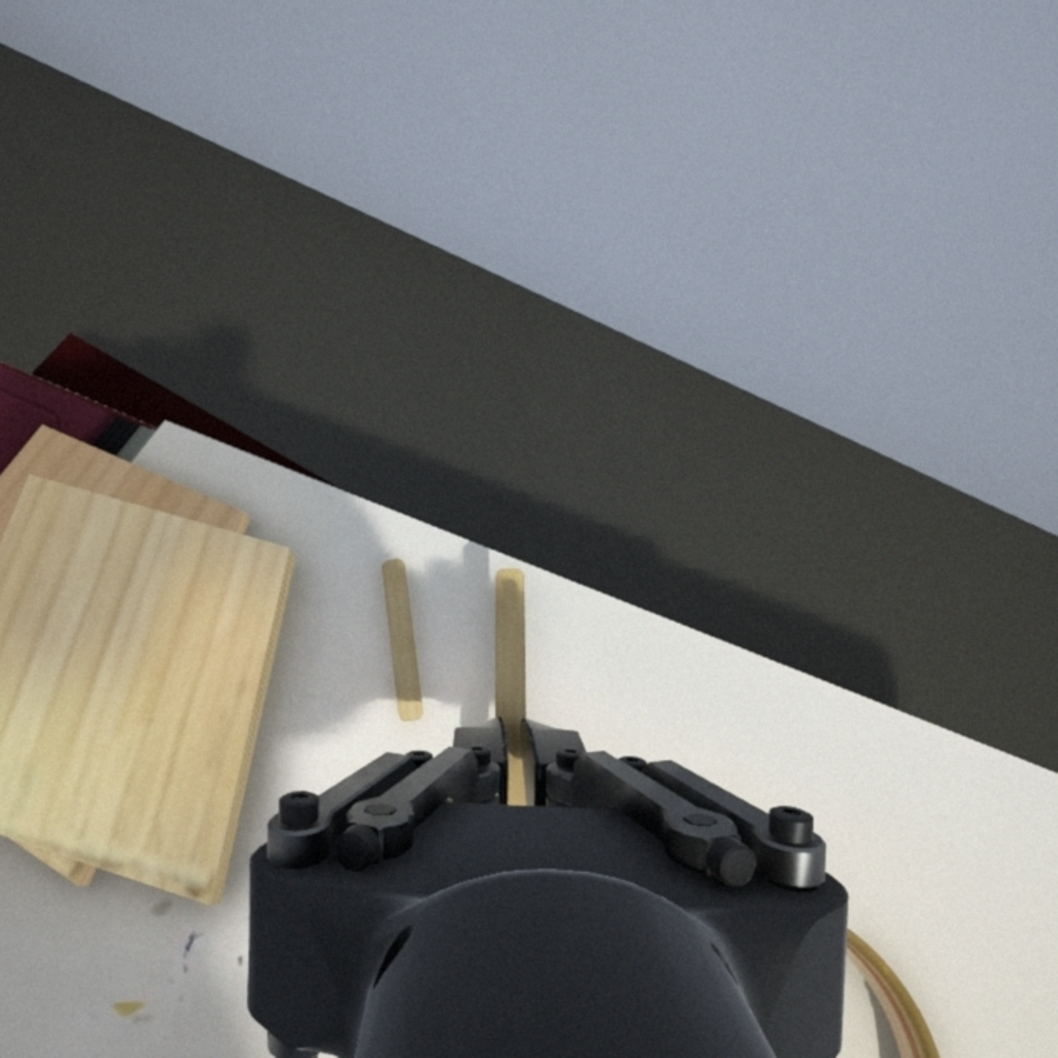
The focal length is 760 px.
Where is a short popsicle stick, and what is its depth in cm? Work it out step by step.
Position in the image: (395, 597)
Opposite edges: (391, 560), (411, 721)
Apparent size = sqrt((411 - 391)**2 + (721 - 560)**2) = 162 px
True size ~ 6.0 cm
Distance from the camera = focal length * true size / apparent size = 760 * 6.0 / 162 = 28.1 cm
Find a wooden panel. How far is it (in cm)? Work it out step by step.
Position in the image: (119, 729)
Opposite edges: (62, 855), (159, 510)
Apparent size = sqrt((159 - 62)**2 + (855 - 510)**2) = 358 px
True size ~ 11.7 cm
Distance from the camera = focal length * true size / apparent size = 760 * 11.7 / 358 = 24.8 cm
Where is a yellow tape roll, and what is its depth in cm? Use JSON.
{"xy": [866, 959], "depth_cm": 21.9}
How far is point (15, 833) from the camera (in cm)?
23.9
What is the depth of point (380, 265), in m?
1.238
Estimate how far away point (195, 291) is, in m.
1.232
